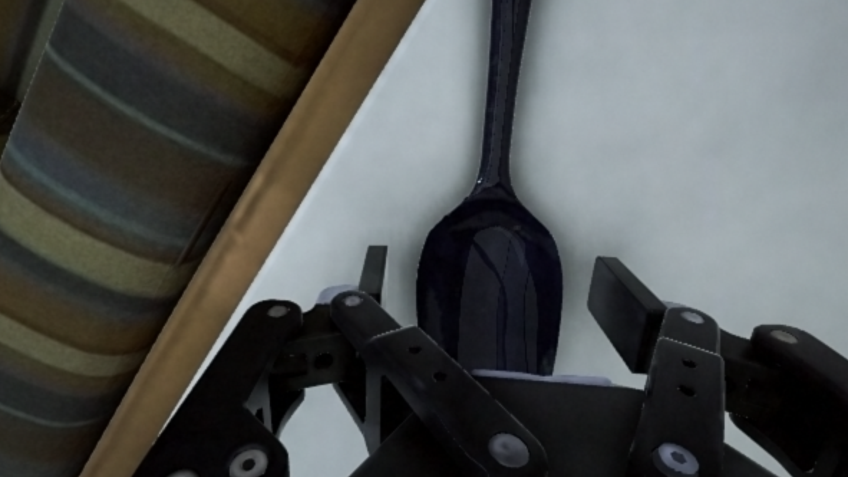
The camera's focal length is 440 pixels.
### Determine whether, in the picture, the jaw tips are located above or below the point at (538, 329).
The jaw tips appear above the point at (538, 329) in the picture.

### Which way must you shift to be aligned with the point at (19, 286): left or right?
Looks like left.

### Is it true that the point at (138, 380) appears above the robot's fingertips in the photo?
No.

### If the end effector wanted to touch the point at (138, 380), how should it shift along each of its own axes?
It's 181 mm left, 96 mm down and 41 mm forward in the gripper's frame.

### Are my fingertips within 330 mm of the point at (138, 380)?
yes

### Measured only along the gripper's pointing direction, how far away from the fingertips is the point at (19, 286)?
Something like 52 mm.

